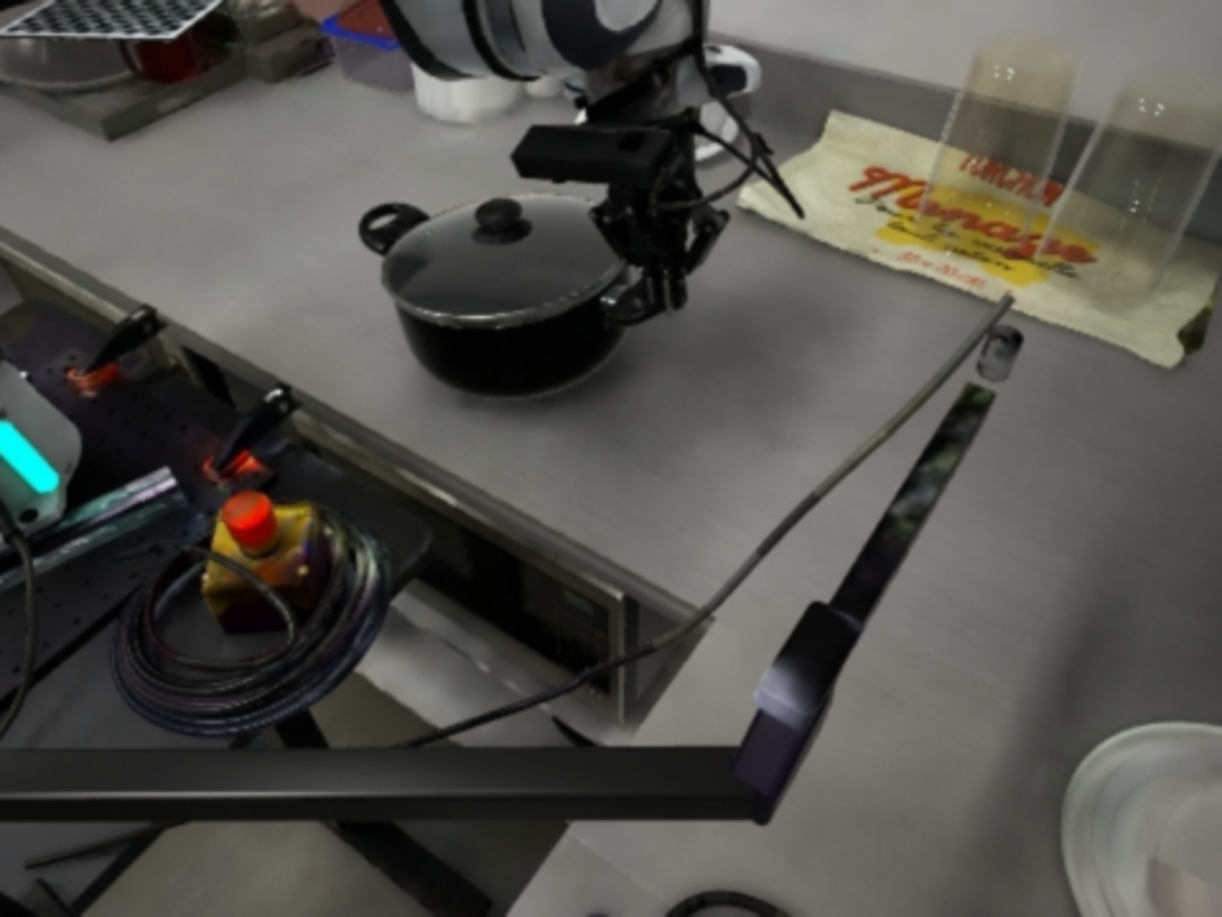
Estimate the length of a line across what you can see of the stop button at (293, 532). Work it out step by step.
Real span ≈ 6.7 cm
Endpoints: (255, 575), (315, 509)
Apparent span = √((315 - 255)² + (575 - 509)²) = 89 px
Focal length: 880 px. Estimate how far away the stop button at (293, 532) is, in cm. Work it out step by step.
Distance from the camera = focal length × real span / apparent span = 880 × 6.7 / 89 = 66.2 cm
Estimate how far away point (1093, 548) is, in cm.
74.9
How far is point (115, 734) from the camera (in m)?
0.624
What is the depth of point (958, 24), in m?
1.066
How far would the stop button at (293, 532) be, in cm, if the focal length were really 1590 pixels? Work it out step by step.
Distance from the camera = focal length × real span / apparent span = 1590 × 6.7 / 89 = 119.7 cm
